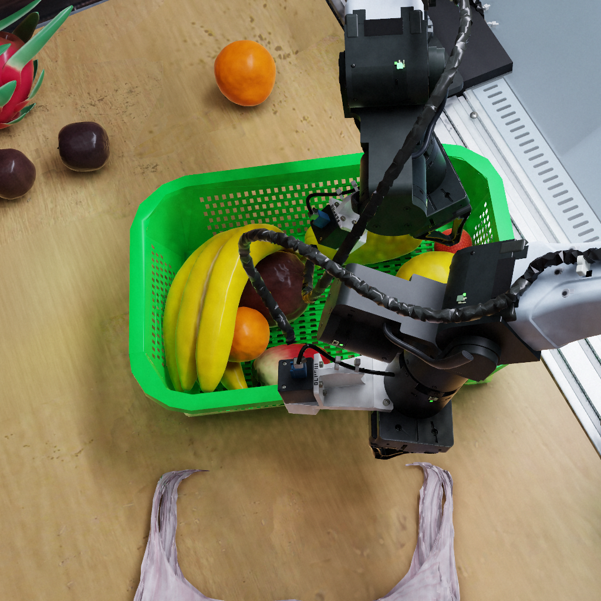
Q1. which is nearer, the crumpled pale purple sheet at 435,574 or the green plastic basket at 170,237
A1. The crumpled pale purple sheet

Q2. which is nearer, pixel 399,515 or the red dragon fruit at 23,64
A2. Pixel 399,515

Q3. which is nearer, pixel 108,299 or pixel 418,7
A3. Pixel 418,7

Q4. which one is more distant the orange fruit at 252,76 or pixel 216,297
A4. The orange fruit at 252,76

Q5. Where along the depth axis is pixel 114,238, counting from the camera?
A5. Approx. 123.6 cm

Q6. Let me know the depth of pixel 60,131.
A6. Approx. 126.3 cm

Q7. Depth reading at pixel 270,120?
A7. Approx. 129.2 cm

